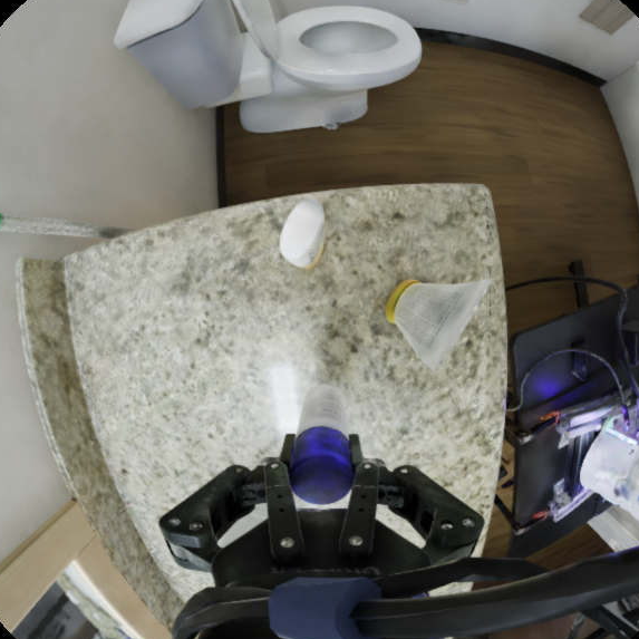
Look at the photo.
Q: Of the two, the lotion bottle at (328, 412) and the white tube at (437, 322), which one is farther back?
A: the lotion bottle
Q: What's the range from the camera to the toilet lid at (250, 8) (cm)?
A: 41.2cm
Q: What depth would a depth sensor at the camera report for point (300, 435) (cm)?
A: 18.2cm
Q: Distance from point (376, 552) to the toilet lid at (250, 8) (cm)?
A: 87.3cm
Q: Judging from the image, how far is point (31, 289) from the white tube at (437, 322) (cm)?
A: 42.6cm
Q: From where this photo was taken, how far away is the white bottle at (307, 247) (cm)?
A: 18.1cm
